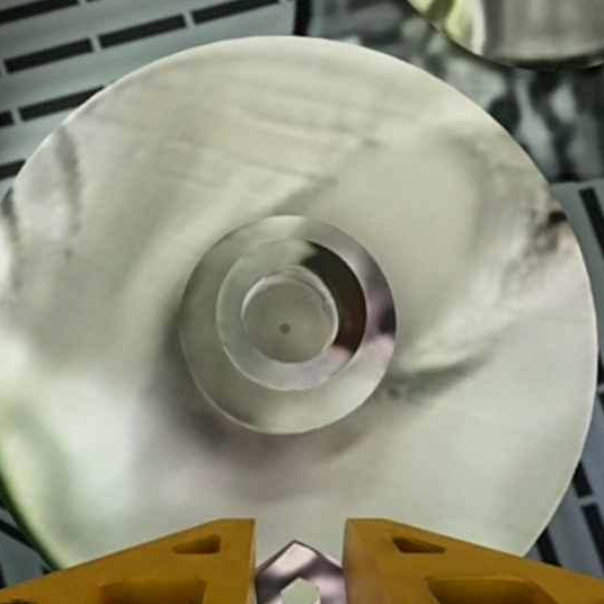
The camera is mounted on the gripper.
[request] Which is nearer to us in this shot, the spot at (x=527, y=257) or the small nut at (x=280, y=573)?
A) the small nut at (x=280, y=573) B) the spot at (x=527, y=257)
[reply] A)
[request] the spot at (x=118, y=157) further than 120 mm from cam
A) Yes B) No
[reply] A)
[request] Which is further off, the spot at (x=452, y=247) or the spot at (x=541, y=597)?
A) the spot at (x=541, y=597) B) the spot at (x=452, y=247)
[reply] B)
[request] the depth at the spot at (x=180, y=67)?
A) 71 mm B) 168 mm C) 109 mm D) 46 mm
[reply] B)
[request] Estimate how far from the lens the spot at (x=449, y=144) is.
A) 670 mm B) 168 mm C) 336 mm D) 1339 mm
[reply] B)
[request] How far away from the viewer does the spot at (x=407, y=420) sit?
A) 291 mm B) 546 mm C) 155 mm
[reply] C)
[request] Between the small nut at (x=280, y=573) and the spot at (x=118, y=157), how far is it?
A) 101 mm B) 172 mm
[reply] A)
